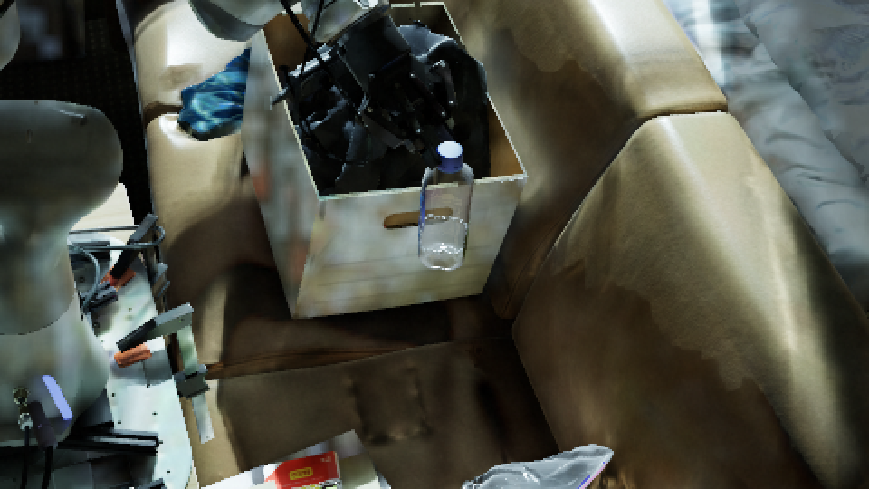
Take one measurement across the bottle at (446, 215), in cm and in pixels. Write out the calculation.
True span ~ 5.7 cm
Opposite edges: (420, 213), (468, 217)
Apparent span = sqrt((468 - 420)**2 + (217 - 213)**2) = 48 px
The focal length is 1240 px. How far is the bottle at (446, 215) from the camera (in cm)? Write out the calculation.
Depth = focal length * true span / apparent span = 1240 * 5.7 / 48 = 147.2 cm
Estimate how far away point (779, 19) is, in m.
1.904
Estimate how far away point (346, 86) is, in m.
1.914
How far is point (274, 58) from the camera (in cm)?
196.1
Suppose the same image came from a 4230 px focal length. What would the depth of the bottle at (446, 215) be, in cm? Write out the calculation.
Depth = focal length * true span / apparent span = 4230 * 5.7 / 48 = 502.3 cm
